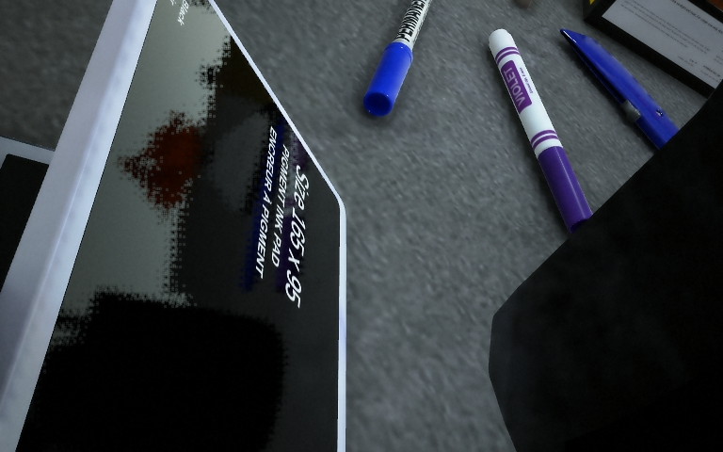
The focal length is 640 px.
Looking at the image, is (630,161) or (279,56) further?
(630,161)

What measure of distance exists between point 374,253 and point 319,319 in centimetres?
7.8

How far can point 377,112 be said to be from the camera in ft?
0.98

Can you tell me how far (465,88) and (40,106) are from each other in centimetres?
21.6

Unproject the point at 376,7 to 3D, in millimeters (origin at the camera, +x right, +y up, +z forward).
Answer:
(8, 122, 356)

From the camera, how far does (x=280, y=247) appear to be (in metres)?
0.17

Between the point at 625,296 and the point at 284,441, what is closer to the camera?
the point at 625,296

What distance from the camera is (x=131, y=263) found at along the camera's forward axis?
0.11m

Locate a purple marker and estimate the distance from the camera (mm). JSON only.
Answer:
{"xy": [522, 103], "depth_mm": 350}

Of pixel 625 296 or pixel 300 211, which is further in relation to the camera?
pixel 300 211

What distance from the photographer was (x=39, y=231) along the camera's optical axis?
0.312 ft

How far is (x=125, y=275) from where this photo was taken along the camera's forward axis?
0.10 meters

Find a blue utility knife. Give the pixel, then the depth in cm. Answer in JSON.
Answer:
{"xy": [623, 90], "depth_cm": 41.6}

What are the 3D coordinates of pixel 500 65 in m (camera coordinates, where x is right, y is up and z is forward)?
(0.080, 0.093, 0.371)

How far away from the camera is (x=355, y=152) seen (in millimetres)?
283

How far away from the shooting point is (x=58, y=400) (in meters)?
0.09

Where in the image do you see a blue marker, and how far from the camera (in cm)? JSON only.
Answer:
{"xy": [416, 15], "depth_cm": 34.5}

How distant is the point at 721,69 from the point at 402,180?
13.07 inches

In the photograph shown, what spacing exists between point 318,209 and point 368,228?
64 mm

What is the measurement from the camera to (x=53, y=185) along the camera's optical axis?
101 millimetres
